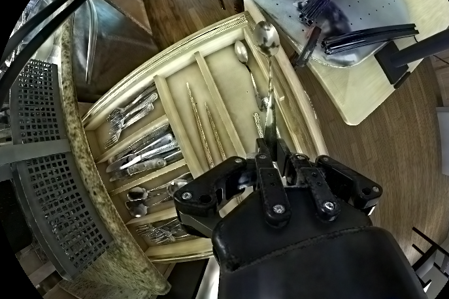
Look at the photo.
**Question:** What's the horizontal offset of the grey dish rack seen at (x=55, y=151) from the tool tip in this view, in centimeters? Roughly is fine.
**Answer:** Left 40 centimeters.

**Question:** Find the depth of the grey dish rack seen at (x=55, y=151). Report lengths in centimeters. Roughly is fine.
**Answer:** 20 centimeters.

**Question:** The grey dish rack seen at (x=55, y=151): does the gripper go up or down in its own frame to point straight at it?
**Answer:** Down.

